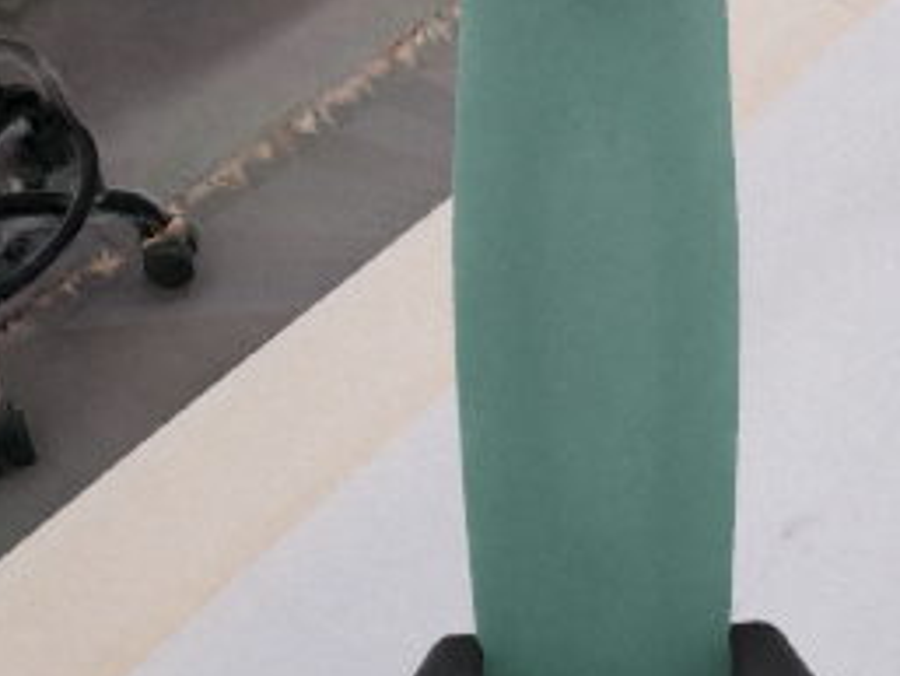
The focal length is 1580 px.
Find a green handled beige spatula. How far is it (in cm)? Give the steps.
Location: (611, 565)
Opposite edges: (455, 357), (738, 357)
Size in the image = 738 - 455 = 283 px
Actual size ≈ 1.7 cm
Depth = focal length · actual size / size in the image = 1580 · 1.7 / 283 = 9.5 cm
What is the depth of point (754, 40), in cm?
75.4
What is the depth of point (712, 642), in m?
0.100
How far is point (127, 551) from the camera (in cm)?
55.6
